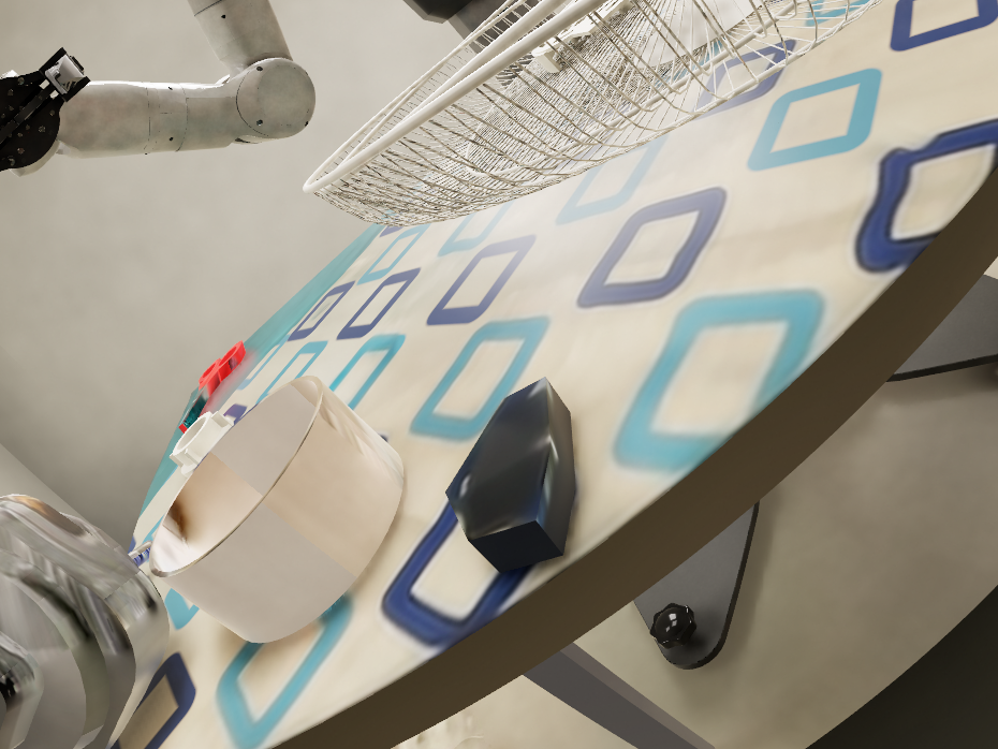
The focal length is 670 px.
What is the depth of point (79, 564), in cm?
18.0
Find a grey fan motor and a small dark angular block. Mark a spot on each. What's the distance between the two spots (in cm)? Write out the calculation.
Grey fan motor: pixel (47, 685), depth ≈ 15.3 cm
Small dark angular block: pixel (519, 439), depth ≈ 14.7 cm
Offset in the image plane ≈ 15.4 cm
Depth offset = 15.3 − 14.7 = 0.6 cm
Distance = √(offset in the image plane² + depth offset²) = √(15.4² + 0.6²) = 15.4 cm
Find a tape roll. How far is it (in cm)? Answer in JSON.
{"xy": [276, 510], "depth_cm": 16.2}
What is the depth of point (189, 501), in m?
0.220
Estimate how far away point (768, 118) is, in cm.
20.0
